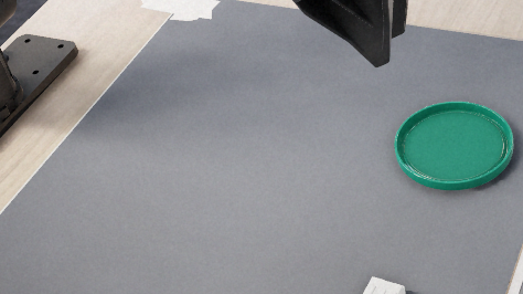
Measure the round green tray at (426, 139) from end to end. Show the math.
True size ≈ 9.2 cm
Opposite edges: (393, 145), (512, 145)
Apparent size = 512 - 393 = 119 px
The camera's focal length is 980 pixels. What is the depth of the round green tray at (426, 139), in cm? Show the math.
Distance = focal length * true size / apparent size = 980 * 9.2 / 119 = 75.8 cm
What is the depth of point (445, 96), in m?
0.818
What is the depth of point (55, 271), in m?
0.723
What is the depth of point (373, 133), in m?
0.795
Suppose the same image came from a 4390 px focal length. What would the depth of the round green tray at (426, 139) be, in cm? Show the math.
Distance = focal length * true size / apparent size = 4390 * 9.2 / 119 = 339.4 cm
